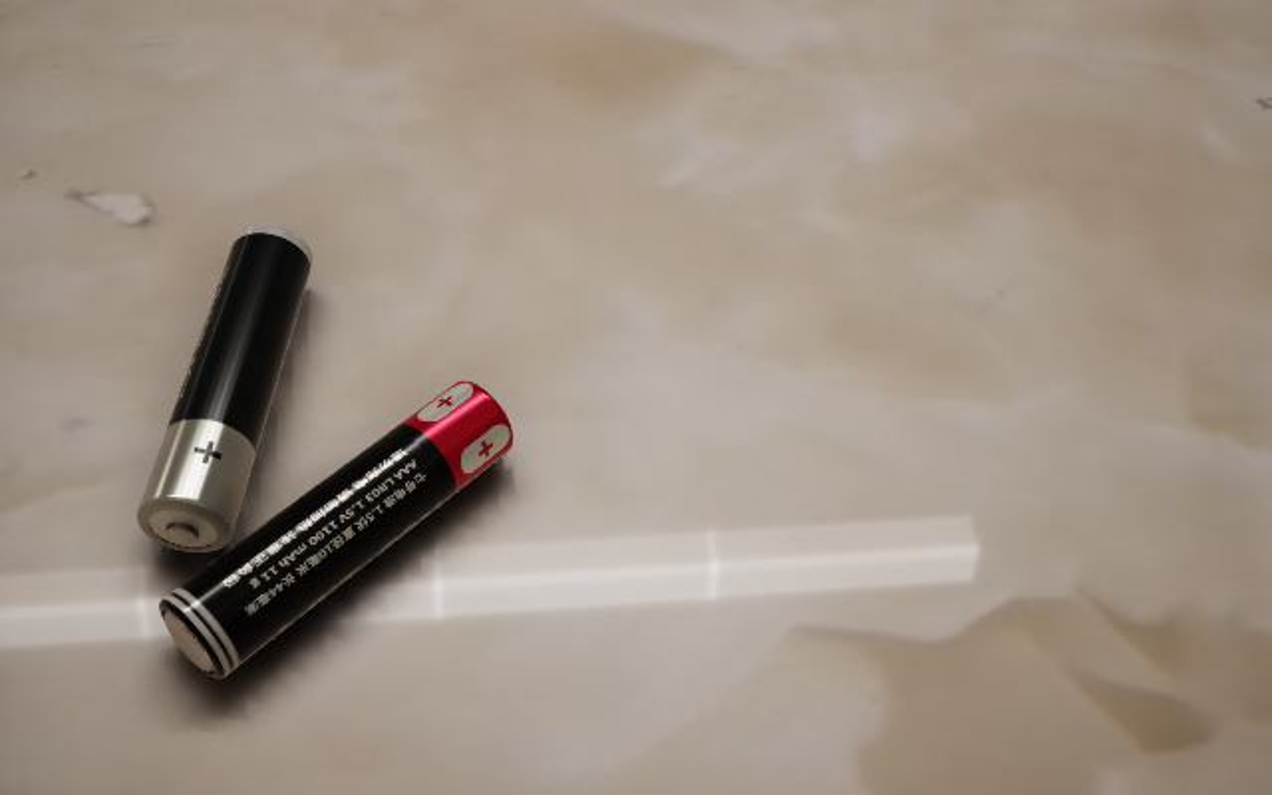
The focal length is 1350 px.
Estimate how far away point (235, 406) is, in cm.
14.9
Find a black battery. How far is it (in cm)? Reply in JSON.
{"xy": [470, 418], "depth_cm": 15.0}
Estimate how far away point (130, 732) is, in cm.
13.4
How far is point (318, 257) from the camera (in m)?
0.177
